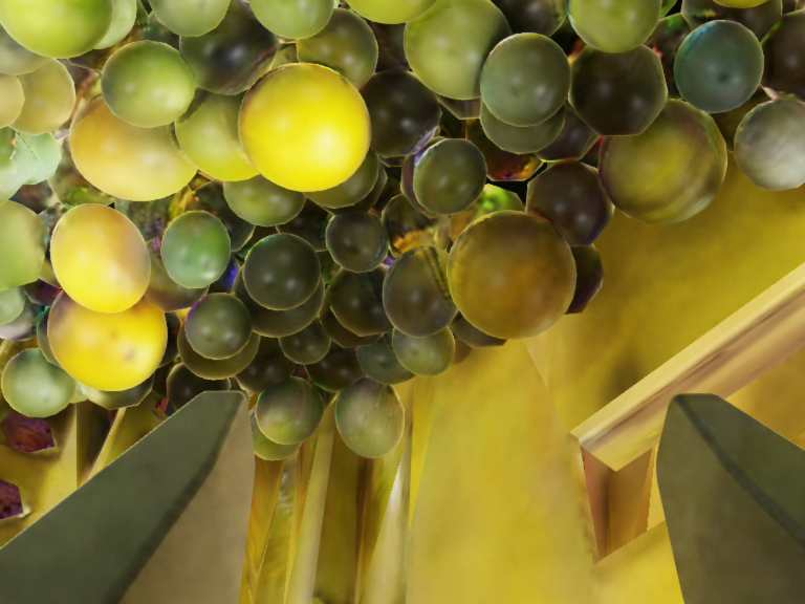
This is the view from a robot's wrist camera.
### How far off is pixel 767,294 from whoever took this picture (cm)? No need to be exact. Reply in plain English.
The image puts pixel 767,294 at a depth of 18 centimeters.

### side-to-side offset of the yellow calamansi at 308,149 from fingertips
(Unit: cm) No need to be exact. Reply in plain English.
Centering the tool tip on the yellow calamansi at 308,149 calls for a sideways translation of 2 centimeters left.

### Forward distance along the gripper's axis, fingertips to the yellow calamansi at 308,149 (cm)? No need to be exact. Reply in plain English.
To be level with the yellow calamansi at 308,149, the gripper must still advance 10 centimeters.

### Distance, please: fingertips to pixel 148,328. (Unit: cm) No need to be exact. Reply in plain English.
The gap from the gripper tips to pixel 148,328 is around 15 centimeters.

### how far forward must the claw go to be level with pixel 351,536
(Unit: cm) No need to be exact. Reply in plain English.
In the pointing direction, the distance still to close between the jaws and pixel 351,536 is 12 centimeters.

